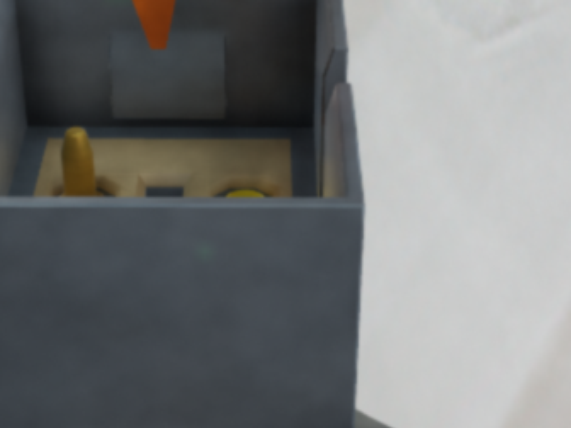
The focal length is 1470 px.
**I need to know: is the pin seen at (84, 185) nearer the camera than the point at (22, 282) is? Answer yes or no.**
No.

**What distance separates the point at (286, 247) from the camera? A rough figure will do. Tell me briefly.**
Depth: 15 cm.

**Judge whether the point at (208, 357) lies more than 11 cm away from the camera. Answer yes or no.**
Yes.

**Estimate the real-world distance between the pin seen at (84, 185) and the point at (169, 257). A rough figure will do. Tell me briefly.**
4 cm or so.

